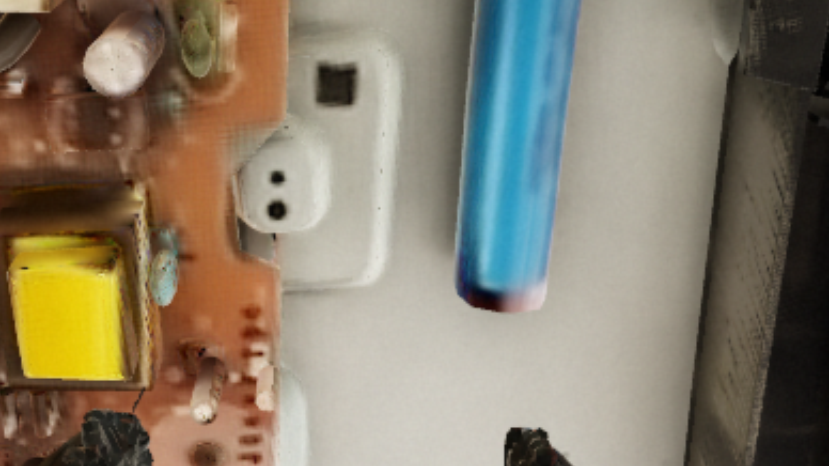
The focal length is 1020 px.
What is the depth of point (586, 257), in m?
0.207
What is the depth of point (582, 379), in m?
0.218
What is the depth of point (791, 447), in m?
0.220
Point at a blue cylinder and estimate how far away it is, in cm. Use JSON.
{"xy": [530, 56], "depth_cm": 16.9}
